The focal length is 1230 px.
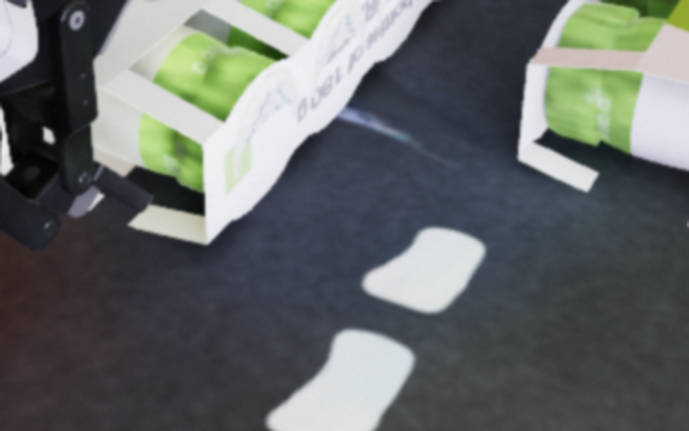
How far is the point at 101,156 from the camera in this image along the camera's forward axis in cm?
48.3

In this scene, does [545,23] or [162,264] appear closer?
[162,264]

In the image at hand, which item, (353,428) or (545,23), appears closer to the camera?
(353,428)

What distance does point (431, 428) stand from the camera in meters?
0.384

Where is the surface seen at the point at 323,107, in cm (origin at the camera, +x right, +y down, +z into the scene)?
(-0.8, -4.4, 49.9)

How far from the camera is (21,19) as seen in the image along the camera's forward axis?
0.233m

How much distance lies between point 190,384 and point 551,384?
11.6cm

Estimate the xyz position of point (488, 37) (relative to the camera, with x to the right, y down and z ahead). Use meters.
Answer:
(0.067, -0.083, 0.571)

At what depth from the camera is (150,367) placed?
398 millimetres

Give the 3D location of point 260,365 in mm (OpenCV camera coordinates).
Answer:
(-27, 49, 401)

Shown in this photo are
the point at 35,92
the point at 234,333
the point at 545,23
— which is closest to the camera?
the point at 35,92

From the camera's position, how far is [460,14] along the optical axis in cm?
58.7

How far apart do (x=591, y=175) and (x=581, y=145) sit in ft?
0.069

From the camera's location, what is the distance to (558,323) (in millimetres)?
423

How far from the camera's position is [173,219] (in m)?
0.453

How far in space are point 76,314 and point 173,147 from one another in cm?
7.1

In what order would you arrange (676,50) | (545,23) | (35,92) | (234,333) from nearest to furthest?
(35,92)
(234,333)
(676,50)
(545,23)

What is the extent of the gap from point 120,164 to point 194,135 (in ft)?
0.254

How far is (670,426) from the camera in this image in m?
0.389

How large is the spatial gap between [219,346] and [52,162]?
3.24 inches

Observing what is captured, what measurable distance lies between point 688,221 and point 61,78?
0.248 m

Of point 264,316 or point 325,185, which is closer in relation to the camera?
point 264,316

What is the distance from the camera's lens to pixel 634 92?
0.469 m
